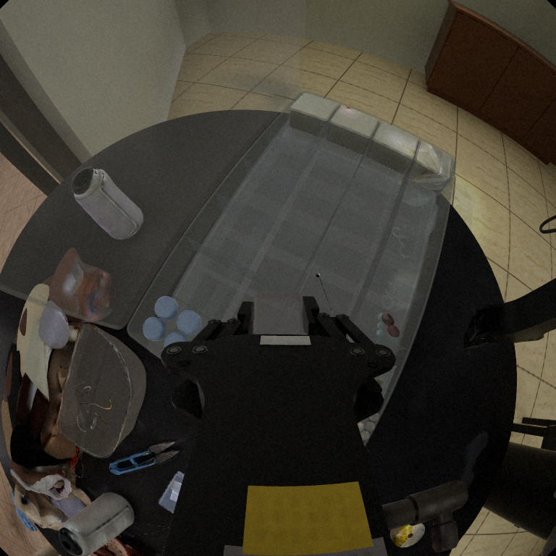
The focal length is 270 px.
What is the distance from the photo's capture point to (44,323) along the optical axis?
20.8 cm

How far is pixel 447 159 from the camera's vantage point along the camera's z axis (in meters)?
0.258

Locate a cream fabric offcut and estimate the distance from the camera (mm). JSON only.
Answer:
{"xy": [35, 365], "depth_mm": 196}

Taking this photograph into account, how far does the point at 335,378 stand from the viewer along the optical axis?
81 millimetres

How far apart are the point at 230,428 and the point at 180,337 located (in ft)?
0.577

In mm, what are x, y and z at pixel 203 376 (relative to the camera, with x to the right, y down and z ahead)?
(-24, 32, 81)

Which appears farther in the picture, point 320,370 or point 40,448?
point 40,448

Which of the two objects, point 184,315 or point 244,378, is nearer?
point 244,378

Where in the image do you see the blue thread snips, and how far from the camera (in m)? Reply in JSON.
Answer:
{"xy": [117, 472], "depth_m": 0.213}

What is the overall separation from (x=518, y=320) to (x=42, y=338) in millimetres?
439

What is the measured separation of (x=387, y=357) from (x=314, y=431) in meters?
0.046

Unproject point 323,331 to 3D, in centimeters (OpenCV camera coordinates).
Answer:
(2.2, 2.6, 12.5)

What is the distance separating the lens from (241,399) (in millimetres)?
72

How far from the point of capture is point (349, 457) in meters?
0.051

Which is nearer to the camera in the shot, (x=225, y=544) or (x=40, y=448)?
(x=225, y=544)

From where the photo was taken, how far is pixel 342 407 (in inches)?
2.69

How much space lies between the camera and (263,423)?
0.206 ft

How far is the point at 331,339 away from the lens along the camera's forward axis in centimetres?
10.6

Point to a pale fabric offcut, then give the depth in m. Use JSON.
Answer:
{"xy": [50, 331], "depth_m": 0.206}

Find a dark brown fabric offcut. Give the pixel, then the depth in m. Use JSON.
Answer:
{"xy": [28, 408], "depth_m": 0.180}

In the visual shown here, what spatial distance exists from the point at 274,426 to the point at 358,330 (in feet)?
0.236
